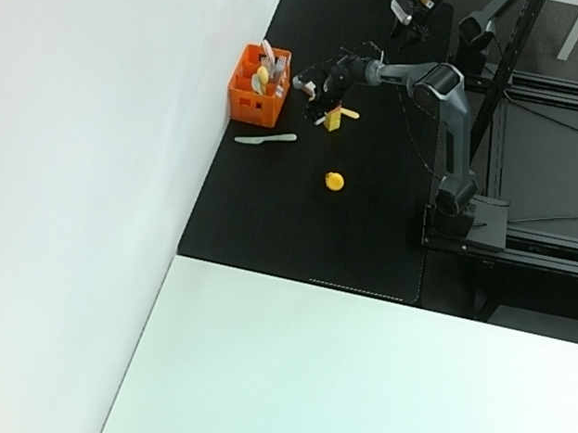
* **the orange cutlery holder near (x=240, y=100) depth:** 172 cm
* **camera-to-spot at pixel (x=455, y=188) distance:** 130 cm
* **camera depth of the spot at pixel (x=509, y=70):** 133 cm
* **depth reading for the spot at pixel (x=460, y=38):** 170 cm
* **the spot at pixel (x=247, y=48) observed depth:** 170 cm
* **the spot at pixel (x=81, y=378) distance to camera:** 107 cm
